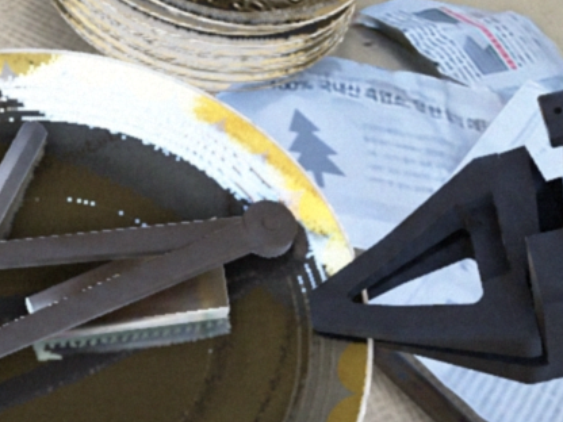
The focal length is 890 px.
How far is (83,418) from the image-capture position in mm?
283

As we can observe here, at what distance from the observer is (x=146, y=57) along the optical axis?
53.9 centimetres

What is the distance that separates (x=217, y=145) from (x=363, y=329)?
9.4 cm

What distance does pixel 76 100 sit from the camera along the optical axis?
1.101 ft

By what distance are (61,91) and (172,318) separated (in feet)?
0.322

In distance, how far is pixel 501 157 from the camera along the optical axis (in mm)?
291

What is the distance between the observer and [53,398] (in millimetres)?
285

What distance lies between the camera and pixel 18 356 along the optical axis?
0.954 ft

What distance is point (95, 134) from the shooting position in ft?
1.100

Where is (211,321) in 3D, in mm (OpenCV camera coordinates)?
(-24, 39, 311)

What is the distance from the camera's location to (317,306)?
0.305m

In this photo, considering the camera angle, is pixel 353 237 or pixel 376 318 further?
pixel 353 237

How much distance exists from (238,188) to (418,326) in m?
0.091

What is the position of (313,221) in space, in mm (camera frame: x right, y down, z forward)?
(12, 4, 325)

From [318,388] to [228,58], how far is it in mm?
290

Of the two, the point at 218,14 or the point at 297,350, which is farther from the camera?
the point at 218,14

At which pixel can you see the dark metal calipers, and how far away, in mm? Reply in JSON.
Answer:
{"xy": [213, 236], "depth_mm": 305}

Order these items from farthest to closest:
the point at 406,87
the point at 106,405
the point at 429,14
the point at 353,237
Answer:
1. the point at 429,14
2. the point at 406,87
3. the point at 353,237
4. the point at 106,405
